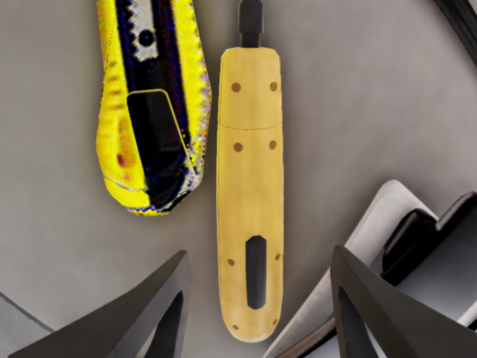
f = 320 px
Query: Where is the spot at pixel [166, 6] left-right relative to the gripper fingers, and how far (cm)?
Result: 3.0 centimeters to the left
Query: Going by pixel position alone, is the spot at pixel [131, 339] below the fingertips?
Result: yep
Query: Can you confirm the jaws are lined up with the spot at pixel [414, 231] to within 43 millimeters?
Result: nope
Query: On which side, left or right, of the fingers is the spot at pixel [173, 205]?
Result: left
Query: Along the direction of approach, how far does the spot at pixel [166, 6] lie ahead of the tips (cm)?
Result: 2.0 centimeters
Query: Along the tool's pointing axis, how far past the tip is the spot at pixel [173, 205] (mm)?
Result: 14 millimeters
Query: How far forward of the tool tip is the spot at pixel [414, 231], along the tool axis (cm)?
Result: 1.5 centimeters
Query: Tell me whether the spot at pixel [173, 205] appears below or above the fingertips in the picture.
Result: above
